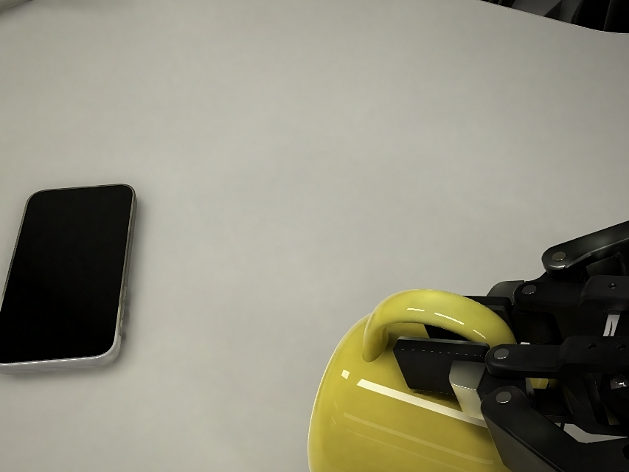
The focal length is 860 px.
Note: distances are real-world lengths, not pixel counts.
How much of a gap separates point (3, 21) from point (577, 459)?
0.668 m

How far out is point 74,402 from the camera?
467 millimetres

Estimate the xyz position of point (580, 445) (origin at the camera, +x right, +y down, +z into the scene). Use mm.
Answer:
(75, 59, 247)

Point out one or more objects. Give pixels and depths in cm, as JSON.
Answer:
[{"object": "smartphone", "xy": [70, 262], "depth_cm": 52.7}]

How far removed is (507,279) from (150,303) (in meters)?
0.214

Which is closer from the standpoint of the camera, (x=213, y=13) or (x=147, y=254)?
(x=147, y=254)

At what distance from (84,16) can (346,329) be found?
420mm

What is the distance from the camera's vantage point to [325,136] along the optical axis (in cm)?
62.1

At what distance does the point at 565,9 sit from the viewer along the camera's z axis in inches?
43.29

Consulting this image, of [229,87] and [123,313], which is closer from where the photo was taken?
[123,313]

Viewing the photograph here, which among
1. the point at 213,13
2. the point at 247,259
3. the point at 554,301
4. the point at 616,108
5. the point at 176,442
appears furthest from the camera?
the point at 213,13

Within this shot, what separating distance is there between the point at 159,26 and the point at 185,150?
17.4cm

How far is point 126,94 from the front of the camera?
66.8 cm

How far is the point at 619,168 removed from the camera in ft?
1.912

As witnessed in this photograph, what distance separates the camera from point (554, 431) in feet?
0.833

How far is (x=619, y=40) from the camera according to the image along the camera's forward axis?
0.690 metres

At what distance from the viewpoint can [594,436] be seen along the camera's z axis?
17.31 inches

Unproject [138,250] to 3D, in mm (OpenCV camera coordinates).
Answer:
(-112, 9, 547)
